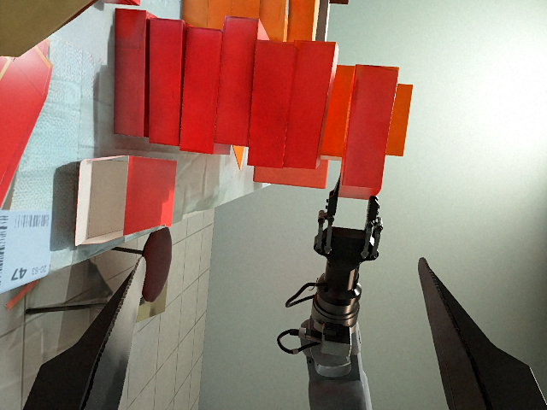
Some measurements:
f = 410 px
| the red box located at 370,149 real width | 2.2 in |
| the red box located at 370,149 maximum length | 6.7 in |
| the red box located at 370,149 observed depth | 19.6 in |
